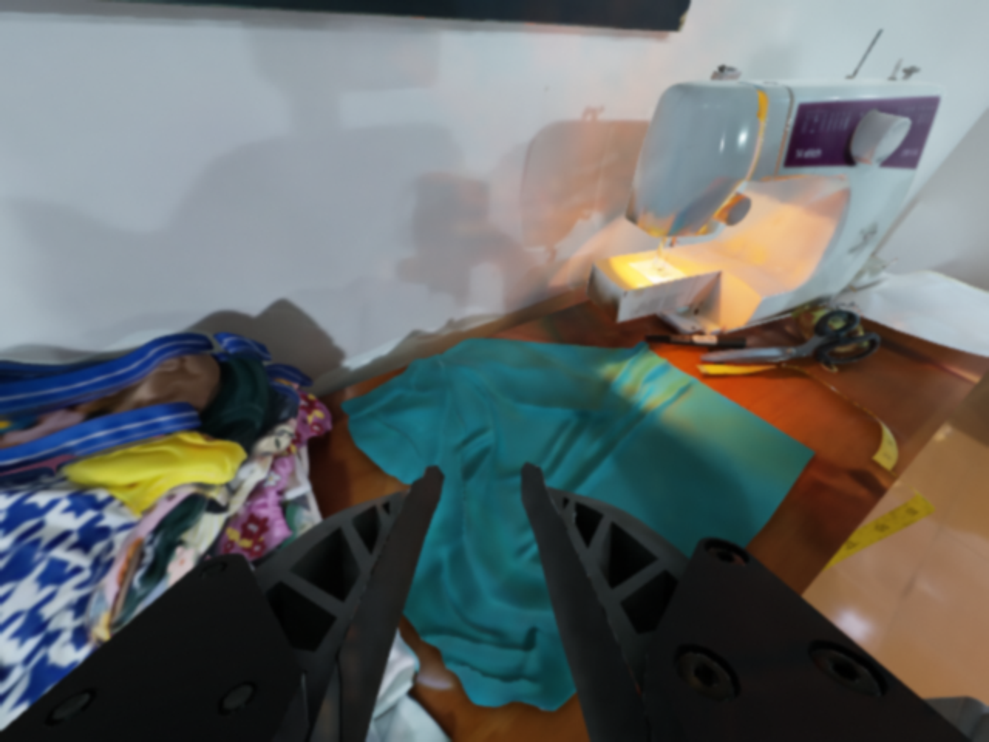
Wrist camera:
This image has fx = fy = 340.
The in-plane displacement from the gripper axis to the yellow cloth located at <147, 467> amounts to 207 mm left and 38 mm down.
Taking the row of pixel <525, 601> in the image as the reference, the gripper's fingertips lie above it.
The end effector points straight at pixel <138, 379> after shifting 270 mm left and 7 mm up.
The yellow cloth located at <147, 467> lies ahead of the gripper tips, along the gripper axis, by 105 mm.
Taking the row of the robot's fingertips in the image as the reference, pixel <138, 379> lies above it.
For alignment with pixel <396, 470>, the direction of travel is left.
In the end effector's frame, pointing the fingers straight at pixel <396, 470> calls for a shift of 81 mm left and 99 mm down.
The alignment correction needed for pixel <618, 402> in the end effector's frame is 181 mm right and 48 mm down.
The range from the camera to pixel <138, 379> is 277 mm.
